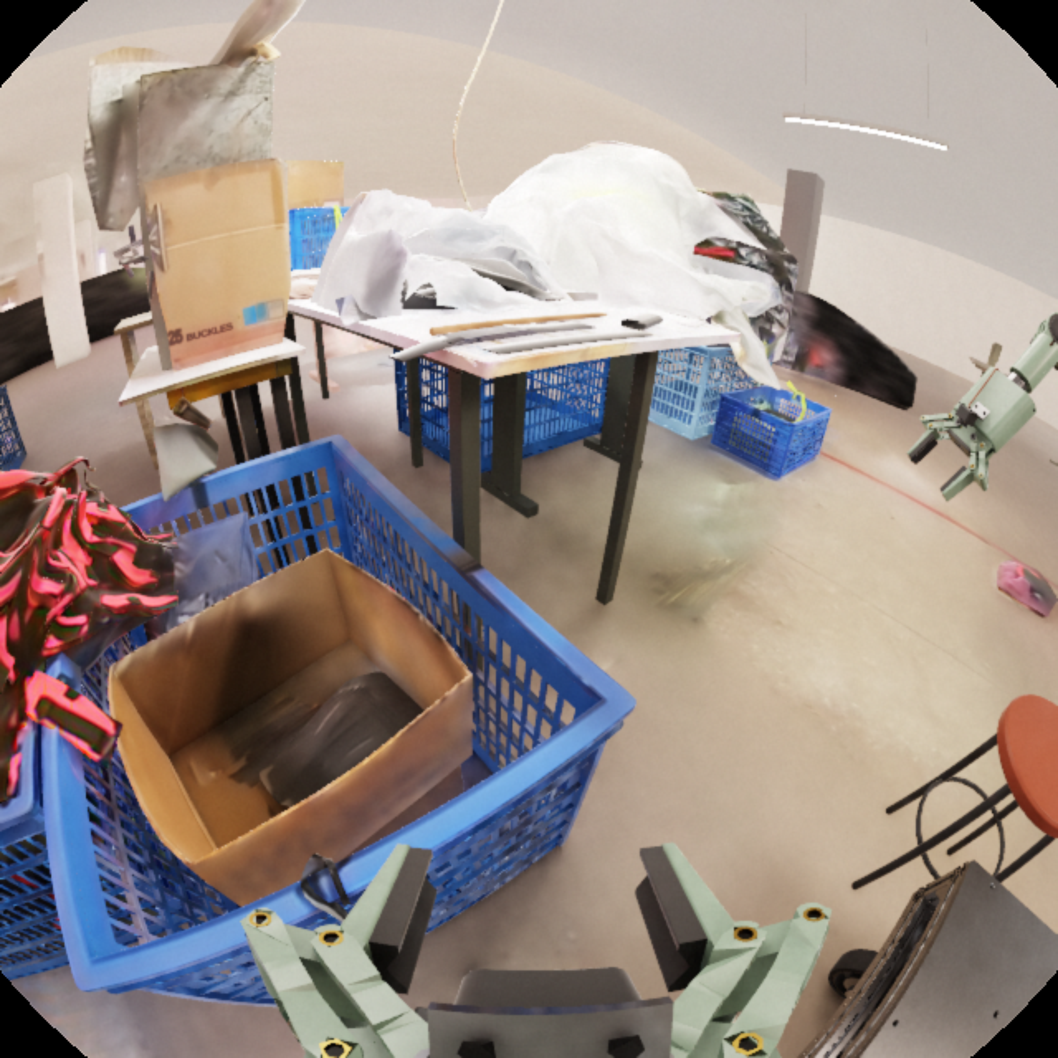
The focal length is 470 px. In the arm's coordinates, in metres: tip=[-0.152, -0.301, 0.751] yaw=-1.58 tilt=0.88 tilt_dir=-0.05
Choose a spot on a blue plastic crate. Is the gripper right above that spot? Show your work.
Blue plastic crate: pixel (490, 830)
Where the gripper would land: (507, 961)
Offset right in the image: about -0.026 m
Offset up in the image: about 0.129 m
Image right, in the arm's axes = (cos(yaw), sin(yaw)) = (cos(-1.58), sin(-1.58)) = (-0.009, -1.000)
Image up, in the arm's axes = (-sin(yaw), cos(yaw)) = (1.000, -0.009)
Move = offset right * image right + offset up * image up = -0.026 * (-0.009, -1.000) + 0.129 * (1.000, -0.009) = (0.129, 0.025) m
Goal = tip + move = (-0.152, -0.301) + (0.129, 0.025) = (-0.023, -0.276) m
Distance to move = sqrt(0.129^2 + 0.025^2) = 0.131 m
Lined up (within 0.02 m)? 0.131 >= 0.02, so no
